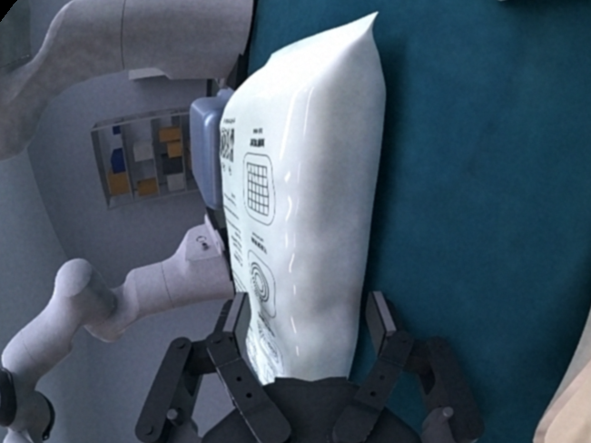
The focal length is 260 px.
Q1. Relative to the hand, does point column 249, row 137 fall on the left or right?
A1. left

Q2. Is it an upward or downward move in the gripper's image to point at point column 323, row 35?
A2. up

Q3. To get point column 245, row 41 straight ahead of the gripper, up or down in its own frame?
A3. up

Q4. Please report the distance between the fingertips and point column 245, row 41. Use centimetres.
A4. 27.5 cm

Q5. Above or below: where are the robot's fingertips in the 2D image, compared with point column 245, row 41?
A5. below

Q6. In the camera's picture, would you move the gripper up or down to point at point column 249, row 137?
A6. up

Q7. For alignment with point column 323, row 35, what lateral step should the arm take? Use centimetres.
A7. 0.8 cm to the right

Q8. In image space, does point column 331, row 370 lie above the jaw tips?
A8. no

